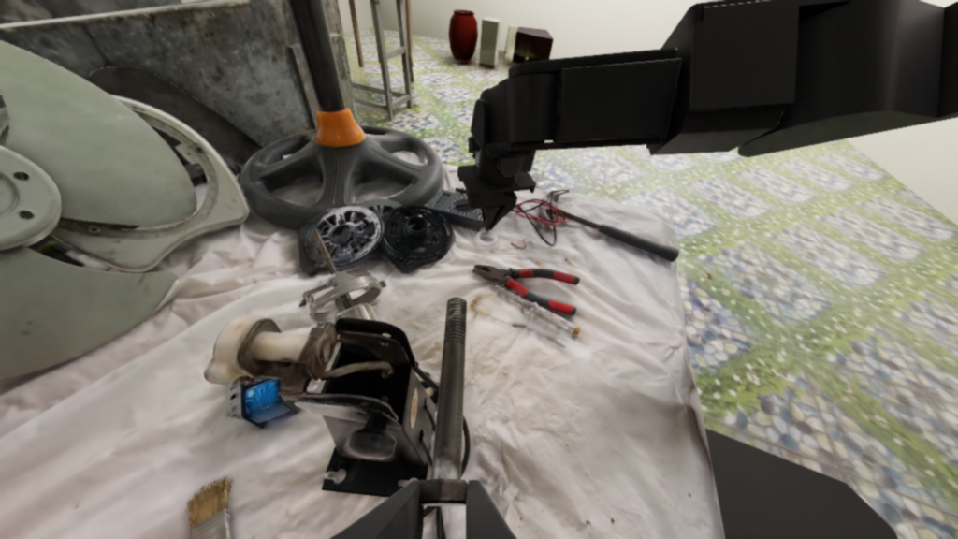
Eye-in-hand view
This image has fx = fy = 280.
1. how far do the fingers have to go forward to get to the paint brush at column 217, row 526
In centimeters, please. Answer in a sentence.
Along the tool axis, the paint brush at column 217, row 526 sits beyond the tool tip by 16.9cm.
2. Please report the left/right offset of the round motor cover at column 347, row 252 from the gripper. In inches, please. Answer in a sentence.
In the left-right direction, the round motor cover at column 347, row 252 is displaced from the claw by 8.0in left.
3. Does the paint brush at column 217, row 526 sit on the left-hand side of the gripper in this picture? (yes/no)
yes
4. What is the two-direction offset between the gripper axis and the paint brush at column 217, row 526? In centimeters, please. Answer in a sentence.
The in-plane displacement from the gripper axis to the paint brush at column 217, row 526 amounts to 20.9cm left and 14.3cm down.
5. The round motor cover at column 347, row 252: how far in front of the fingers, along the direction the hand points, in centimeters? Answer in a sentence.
Along the tool axis, the round motor cover at column 347, row 252 sits beyond the tool tip by 37.3cm.
